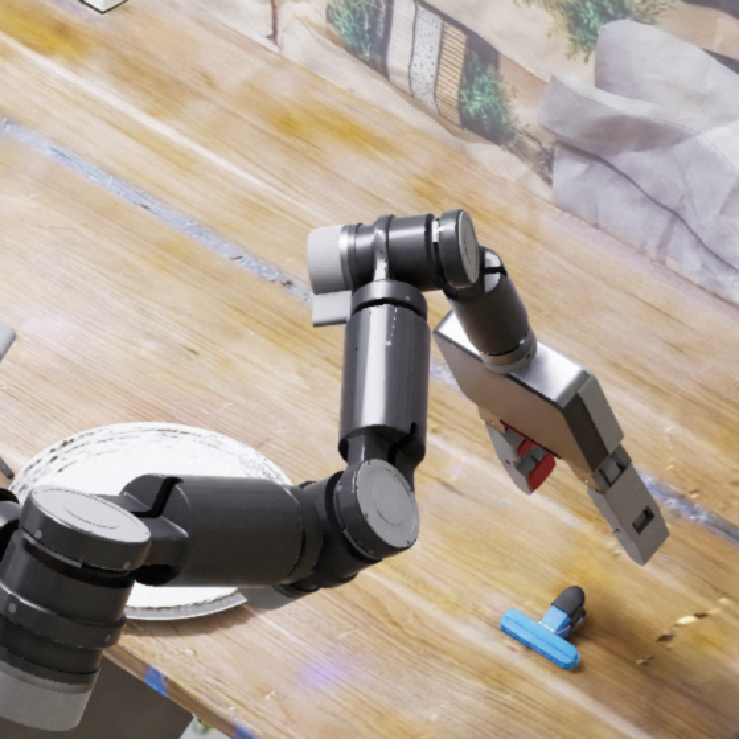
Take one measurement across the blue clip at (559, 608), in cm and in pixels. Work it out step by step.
True span ≈ 6.6 cm
Edges: (534, 650), (574, 585)
Span in pixels = √((574 − 534)² + (650 − 585)²) = 76 px
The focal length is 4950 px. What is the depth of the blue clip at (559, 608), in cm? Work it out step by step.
Depth = focal length × true span ÷ span in pixels = 4950 × 6.6 ÷ 76 = 429.9 cm
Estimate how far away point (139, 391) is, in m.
4.409
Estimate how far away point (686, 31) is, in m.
4.418
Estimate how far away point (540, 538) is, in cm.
427.4
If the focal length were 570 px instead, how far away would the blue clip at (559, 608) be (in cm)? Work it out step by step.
Depth = focal length × true span ÷ span in pixels = 570 × 6.6 ÷ 76 = 49.5 cm
